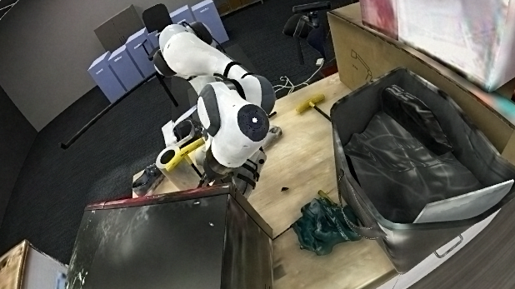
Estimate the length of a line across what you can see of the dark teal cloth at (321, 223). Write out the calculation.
Real span ≈ 13.6 cm
Endpoints: (311, 201), (333, 248)
Span in the image = √((333 − 311)² + (248 − 201)²) = 52 px
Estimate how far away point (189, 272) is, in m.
0.388
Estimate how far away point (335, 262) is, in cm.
61.7
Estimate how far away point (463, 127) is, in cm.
43.6
